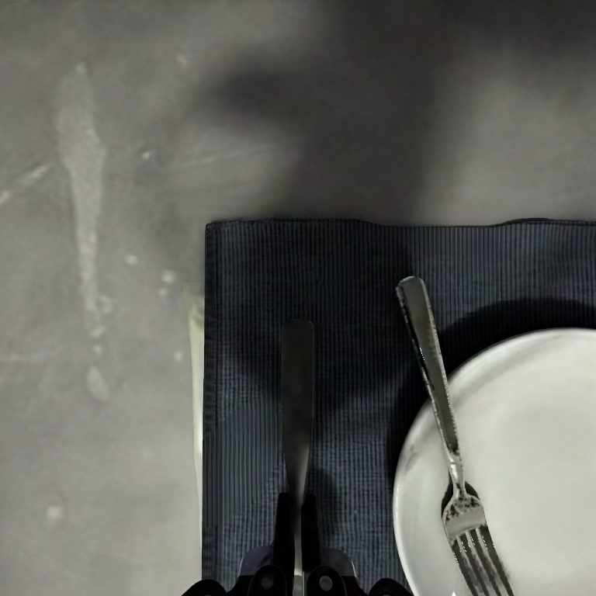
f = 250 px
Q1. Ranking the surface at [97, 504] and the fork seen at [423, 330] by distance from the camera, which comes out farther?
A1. the surface at [97, 504]

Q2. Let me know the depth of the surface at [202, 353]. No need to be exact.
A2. around 7in

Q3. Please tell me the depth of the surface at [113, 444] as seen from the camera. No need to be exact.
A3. around 7in

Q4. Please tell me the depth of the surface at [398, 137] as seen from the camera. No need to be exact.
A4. around 7in

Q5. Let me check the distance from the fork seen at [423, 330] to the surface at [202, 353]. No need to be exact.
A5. around 5in

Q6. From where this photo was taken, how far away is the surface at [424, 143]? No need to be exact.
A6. around 7in

